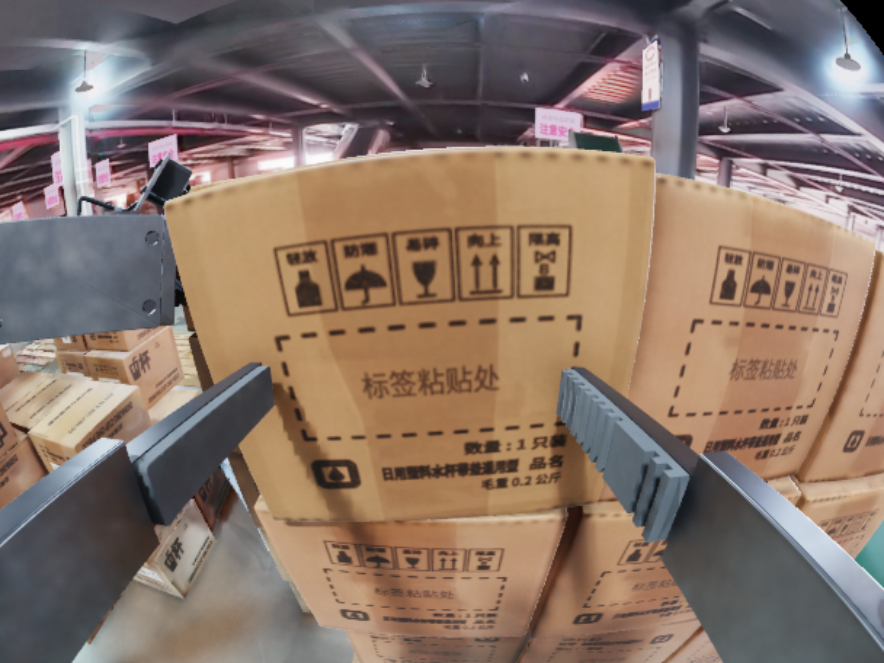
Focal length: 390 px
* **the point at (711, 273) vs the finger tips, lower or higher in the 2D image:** higher
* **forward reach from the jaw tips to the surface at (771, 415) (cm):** 1.4
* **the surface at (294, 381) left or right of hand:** left
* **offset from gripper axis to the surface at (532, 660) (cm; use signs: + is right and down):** [8.7, 23.9]
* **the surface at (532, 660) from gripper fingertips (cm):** 26.2
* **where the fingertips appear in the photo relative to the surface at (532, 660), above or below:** above
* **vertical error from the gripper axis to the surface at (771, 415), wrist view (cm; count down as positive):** 1.6
